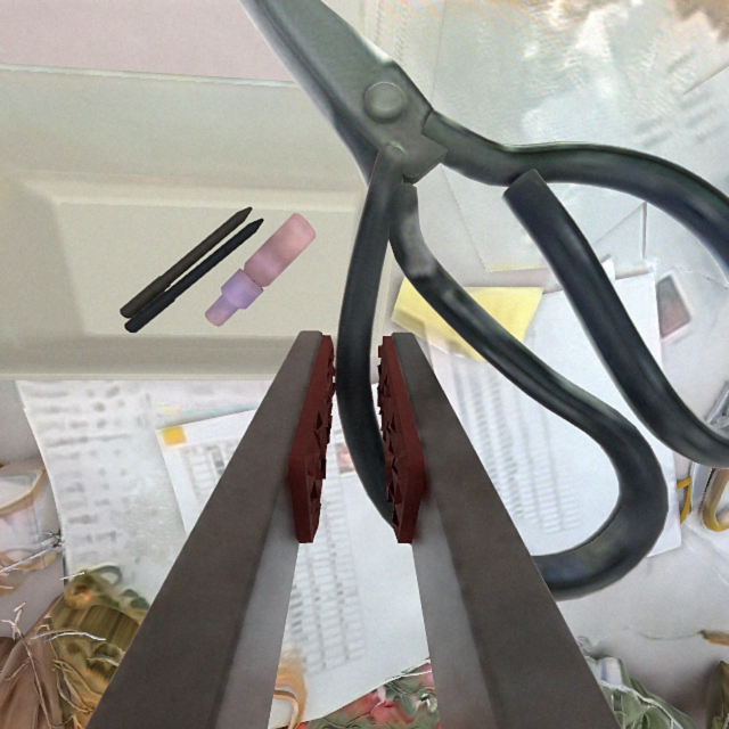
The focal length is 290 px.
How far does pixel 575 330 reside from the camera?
0.934ft

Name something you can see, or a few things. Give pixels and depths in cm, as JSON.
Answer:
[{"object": "black scissors", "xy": [336, 63], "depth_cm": 8.7}, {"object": "gold handled scissors", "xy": [712, 499], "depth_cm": 30.2}, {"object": "pen", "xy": [150, 294], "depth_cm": 24.8}]

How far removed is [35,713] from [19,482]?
179 mm

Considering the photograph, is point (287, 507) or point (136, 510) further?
point (136, 510)

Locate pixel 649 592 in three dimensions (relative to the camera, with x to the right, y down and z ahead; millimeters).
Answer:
(309, 247, 318)

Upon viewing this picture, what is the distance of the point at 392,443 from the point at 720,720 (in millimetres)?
529

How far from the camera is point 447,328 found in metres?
0.273

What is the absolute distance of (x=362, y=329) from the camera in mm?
73

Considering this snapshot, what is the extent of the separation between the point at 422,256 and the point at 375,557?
0.303 m

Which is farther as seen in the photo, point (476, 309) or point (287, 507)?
point (476, 309)

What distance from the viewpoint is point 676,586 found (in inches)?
12.59

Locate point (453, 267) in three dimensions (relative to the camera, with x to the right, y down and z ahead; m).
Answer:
(0.084, -0.092, 0.276)

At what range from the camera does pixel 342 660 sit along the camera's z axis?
280mm

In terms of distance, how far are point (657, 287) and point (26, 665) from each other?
655 mm

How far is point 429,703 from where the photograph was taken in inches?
11.74

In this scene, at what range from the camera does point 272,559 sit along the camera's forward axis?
0.093 feet

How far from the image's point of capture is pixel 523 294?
0.274 m

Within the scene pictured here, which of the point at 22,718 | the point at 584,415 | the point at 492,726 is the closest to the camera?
the point at 492,726
